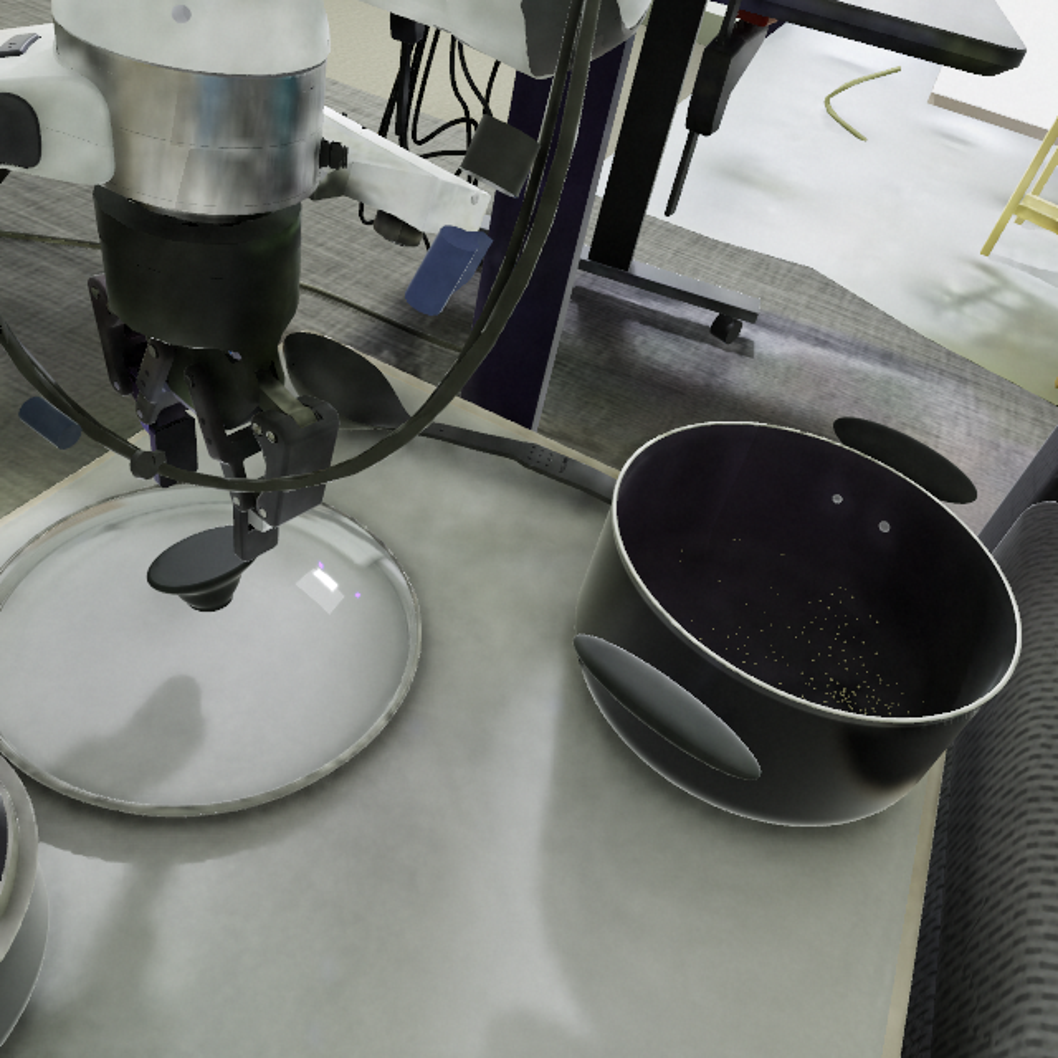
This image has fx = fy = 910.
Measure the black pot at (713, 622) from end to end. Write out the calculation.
True size ≈ 21.9 cm
Endpoints: (595, 548), (1004, 684)
Size in the image = √((1004 - 595)² + (684 - 548)²) = 431 px
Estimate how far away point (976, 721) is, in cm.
72.6
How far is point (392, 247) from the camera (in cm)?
183.8
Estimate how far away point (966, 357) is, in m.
1.980
